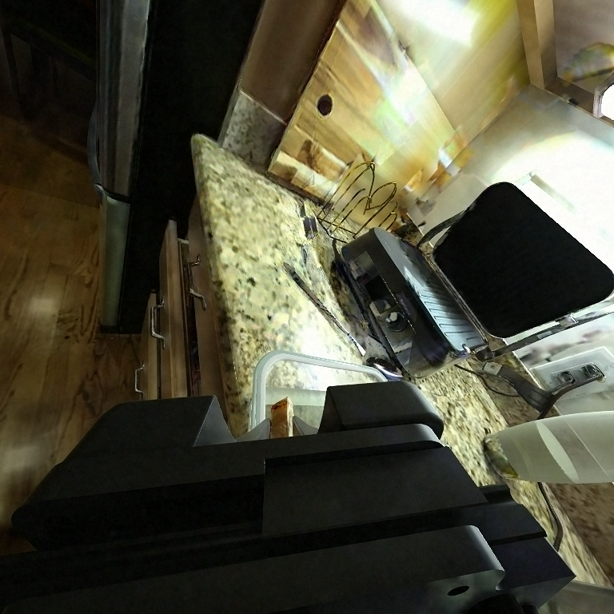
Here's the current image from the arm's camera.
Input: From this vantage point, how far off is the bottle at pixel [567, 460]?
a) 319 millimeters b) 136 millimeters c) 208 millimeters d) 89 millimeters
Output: a
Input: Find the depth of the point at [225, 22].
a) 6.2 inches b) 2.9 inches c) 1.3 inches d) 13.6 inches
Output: d
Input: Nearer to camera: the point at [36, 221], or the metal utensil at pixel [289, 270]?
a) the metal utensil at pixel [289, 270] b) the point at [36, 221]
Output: a
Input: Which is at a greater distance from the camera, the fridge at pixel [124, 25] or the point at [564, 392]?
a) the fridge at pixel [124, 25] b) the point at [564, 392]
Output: b
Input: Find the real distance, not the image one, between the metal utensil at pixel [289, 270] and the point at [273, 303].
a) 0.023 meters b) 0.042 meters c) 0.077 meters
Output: c
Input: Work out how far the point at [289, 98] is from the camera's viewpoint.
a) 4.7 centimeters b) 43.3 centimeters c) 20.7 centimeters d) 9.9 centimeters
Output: b
